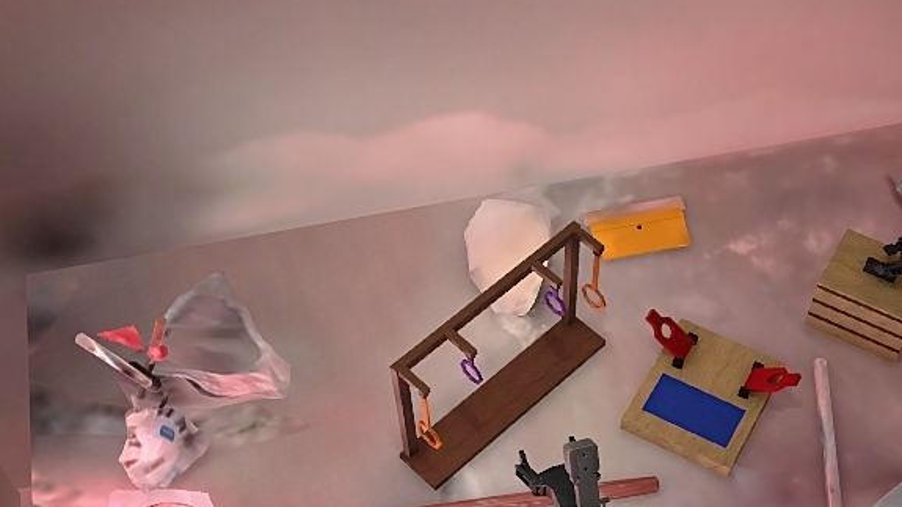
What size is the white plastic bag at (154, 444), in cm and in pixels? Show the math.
True size: about 12.9 cm
Edges: (125, 415), (182, 472)
Apparent size = sqrt((182 - 125)^2 + (472 - 415)^2) = 81 px
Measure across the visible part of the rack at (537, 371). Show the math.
True size: about 42.3 cm
Edges: (401, 438), (599, 268)
Apparent size = sqrt((599 - 401)^2 + (438 - 268)^2) = 261 px
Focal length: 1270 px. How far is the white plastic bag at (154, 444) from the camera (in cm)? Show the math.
Depth = focal length * true size / apparent size = 1270 * 12.9 / 81 = 202.3 cm
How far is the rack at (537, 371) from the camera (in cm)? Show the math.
Depth = focal length * true size / apparent size = 1270 * 42.3 / 261 = 205.8 cm
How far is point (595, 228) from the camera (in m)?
2.379
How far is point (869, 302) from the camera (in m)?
2.152
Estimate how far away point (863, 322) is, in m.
2.193
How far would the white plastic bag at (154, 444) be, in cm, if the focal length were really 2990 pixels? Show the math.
Depth = focal length * true size / apparent size = 2990 * 12.9 / 81 = 476.2 cm
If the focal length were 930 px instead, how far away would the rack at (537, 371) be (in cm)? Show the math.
Depth = focal length * true size / apparent size = 930 * 42.3 / 261 = 150.7 cm
